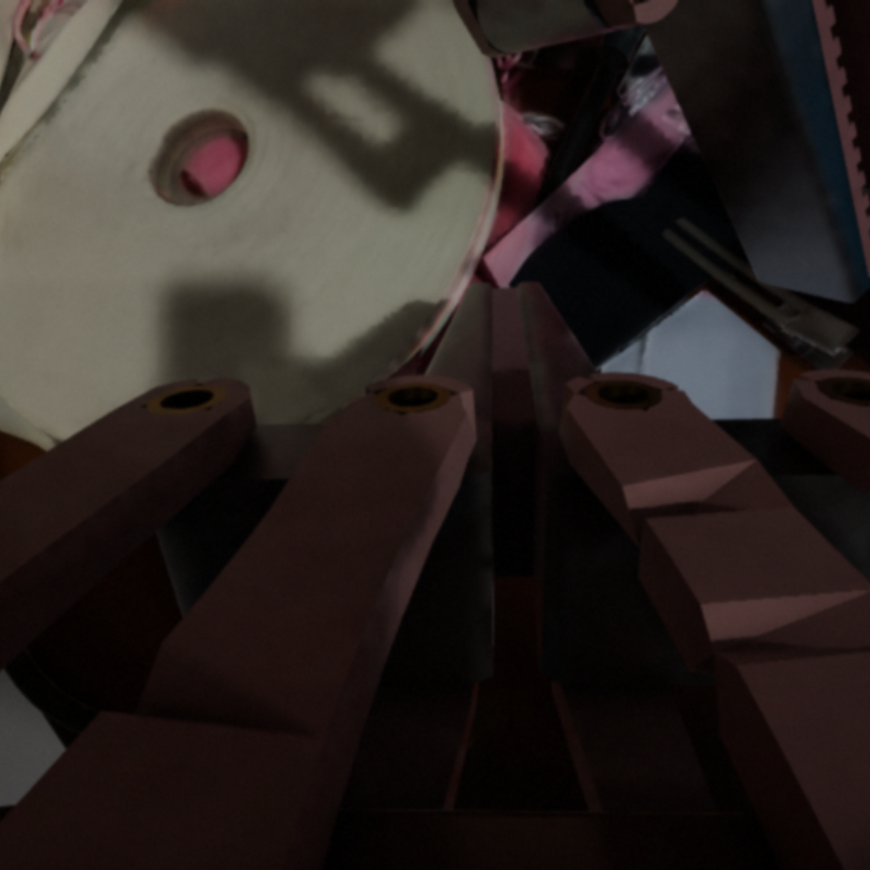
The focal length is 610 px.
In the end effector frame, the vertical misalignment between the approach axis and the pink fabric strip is 2.4 cm up.
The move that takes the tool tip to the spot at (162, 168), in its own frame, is 10.1 cm to the left, 2.5 cm up and 8.7 cm forward.
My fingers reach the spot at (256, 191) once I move 6.7 cm to the left, 2.0 cm up and 7.0 cm forward.
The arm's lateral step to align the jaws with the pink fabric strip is 2.7 cm to the right.
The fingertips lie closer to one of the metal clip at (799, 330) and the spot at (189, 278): the metal clip at (799, 330).
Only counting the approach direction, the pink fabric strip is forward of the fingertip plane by 6.4 cm.
